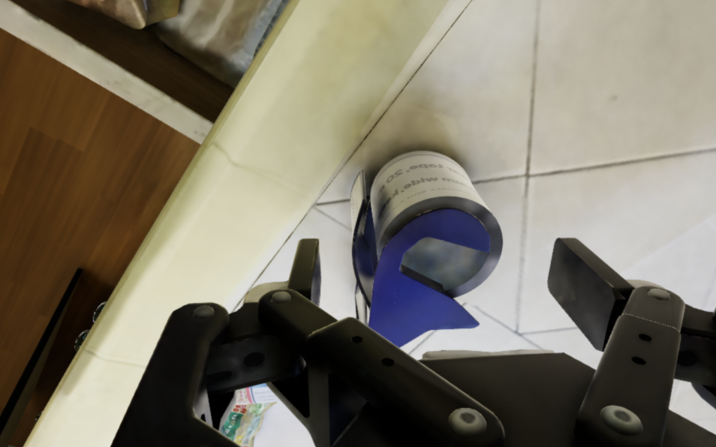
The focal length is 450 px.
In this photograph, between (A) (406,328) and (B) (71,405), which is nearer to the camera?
(A) (406,328)

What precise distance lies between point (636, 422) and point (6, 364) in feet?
6.357

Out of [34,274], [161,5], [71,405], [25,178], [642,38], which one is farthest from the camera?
[34,274]

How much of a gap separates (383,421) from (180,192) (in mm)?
163

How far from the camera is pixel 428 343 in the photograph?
0.277 m

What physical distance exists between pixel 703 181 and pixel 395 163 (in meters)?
0.155

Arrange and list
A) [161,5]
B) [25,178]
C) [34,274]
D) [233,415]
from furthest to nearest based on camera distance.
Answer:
[34,274], [25,178], [233,415], [161,5]

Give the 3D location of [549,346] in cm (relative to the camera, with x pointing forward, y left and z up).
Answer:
(28.0, -11.9, -7.7)

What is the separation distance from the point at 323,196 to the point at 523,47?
0.364ft

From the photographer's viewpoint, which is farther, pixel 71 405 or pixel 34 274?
pixel 34 274

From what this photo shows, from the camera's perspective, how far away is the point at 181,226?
218 mm

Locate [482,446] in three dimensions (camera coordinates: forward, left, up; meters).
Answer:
(0.069, -0.019, -0.034)

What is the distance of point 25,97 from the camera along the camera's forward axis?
3.459 ft

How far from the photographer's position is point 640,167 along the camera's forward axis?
0.217 m

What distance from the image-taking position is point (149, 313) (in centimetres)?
25.0

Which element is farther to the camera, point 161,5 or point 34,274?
point 34,274

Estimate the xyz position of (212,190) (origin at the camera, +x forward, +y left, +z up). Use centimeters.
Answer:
(20.9, 6.8, 1.6)

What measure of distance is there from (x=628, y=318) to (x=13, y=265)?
5.266 feet

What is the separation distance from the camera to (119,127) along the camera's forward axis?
1.099 meters

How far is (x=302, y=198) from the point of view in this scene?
221mm

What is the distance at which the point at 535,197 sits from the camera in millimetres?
224

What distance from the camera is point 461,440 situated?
0.228 feet
